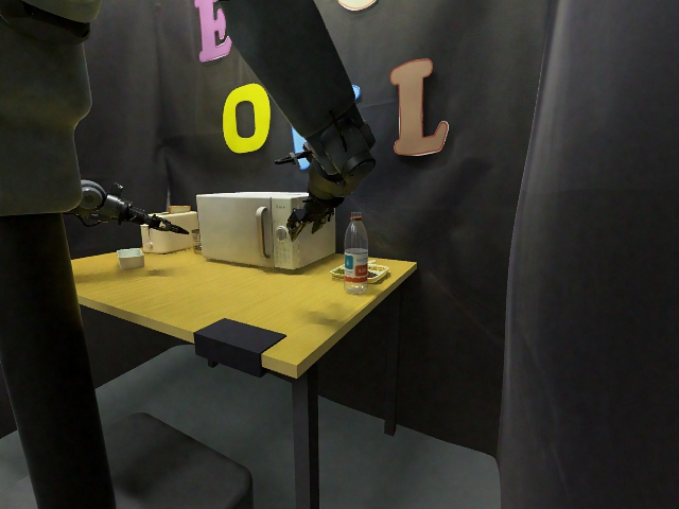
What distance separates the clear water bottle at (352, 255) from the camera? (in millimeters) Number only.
843
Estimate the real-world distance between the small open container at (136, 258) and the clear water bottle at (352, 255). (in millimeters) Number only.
788
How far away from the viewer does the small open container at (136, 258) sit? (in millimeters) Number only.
1103
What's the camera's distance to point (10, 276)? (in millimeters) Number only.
558
